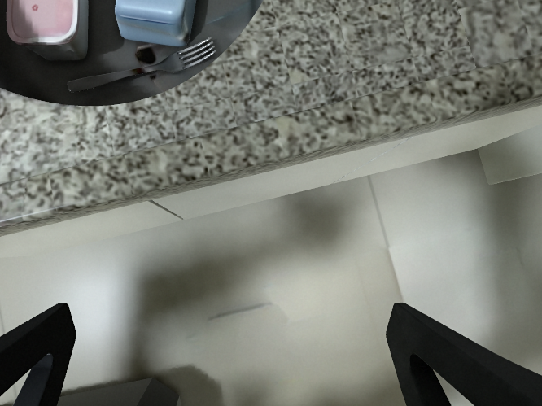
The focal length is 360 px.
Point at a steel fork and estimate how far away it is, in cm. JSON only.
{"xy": [76, 85], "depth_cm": 38.9}
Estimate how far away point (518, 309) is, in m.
1.024
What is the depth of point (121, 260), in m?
1.046
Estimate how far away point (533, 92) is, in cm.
23.8
